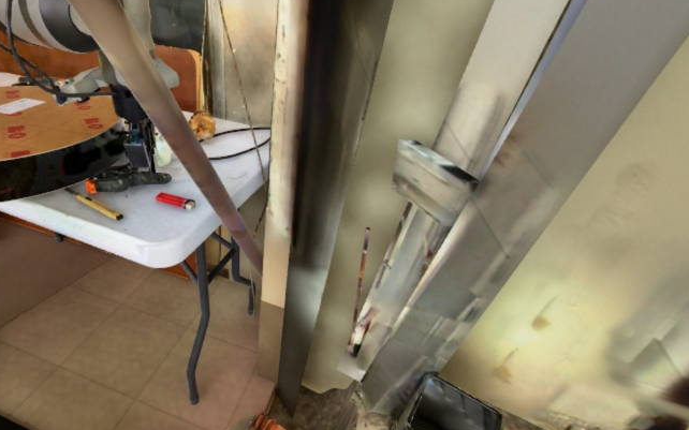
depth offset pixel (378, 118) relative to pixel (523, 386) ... -17.5 centimeters
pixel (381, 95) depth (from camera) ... 67.6 centimeters
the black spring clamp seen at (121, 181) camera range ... 59.5 centimeters
